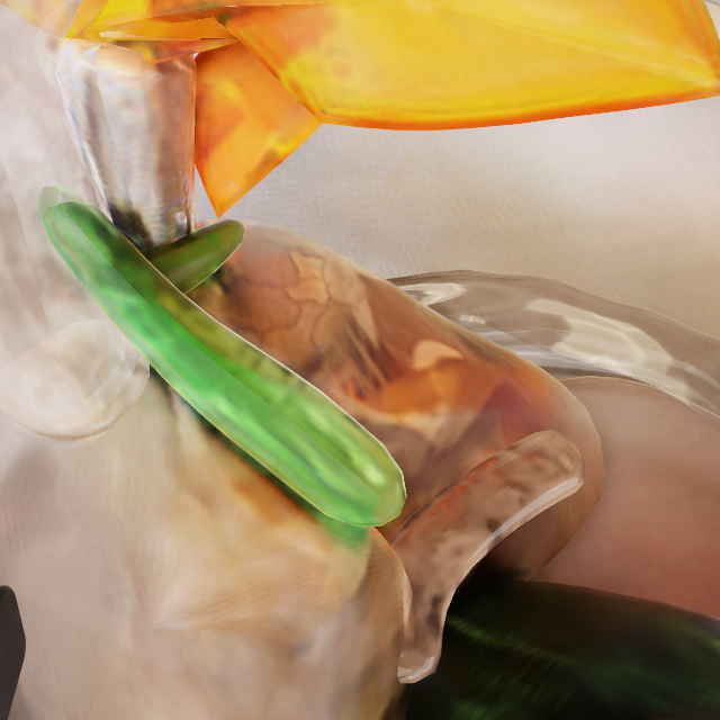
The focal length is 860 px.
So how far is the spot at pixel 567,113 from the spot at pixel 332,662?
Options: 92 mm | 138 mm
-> 138 mm
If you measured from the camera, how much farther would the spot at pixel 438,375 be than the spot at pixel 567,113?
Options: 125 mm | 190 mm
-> 125 mm
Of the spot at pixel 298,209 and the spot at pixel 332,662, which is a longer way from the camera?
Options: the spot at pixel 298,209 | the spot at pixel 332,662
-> the spot at pixel 298,209
